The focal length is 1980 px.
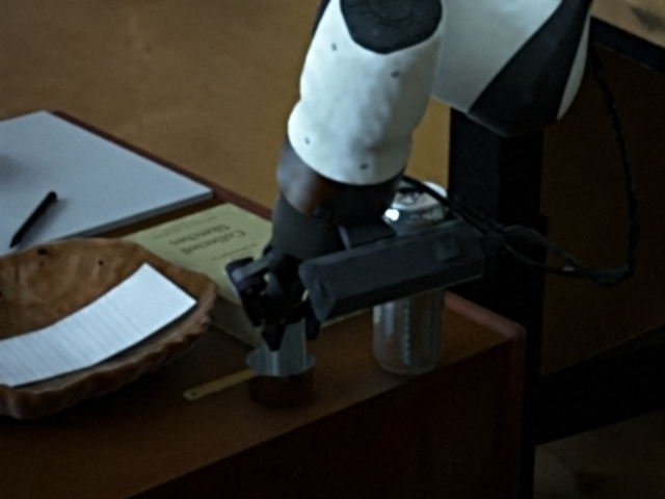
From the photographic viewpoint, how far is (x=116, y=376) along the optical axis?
1517 millimetres

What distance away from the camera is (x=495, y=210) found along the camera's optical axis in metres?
1.92

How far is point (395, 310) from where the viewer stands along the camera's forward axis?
157.9cm

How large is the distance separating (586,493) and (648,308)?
44.5cm

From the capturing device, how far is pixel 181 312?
64.14 inches

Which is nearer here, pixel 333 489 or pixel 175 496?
pixel 175 496

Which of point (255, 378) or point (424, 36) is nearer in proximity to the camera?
point (424, 36)

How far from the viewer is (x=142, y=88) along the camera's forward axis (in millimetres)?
2933

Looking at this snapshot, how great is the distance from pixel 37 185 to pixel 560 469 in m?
0.77

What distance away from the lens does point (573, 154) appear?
97.27 inches

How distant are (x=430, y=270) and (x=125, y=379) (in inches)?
11.23

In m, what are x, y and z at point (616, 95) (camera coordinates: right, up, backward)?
(0.358, 0.194, -2.492)

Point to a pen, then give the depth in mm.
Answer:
(26, 229), 1830 mm

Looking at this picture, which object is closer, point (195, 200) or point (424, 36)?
point (424, 36)

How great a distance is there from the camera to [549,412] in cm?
207.8

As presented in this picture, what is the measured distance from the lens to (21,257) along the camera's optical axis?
67.24 inches

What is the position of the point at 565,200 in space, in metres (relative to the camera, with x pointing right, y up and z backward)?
(0.293, 0.062, -2.490)

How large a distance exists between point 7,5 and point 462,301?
163.6cm

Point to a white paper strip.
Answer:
[99, 325]
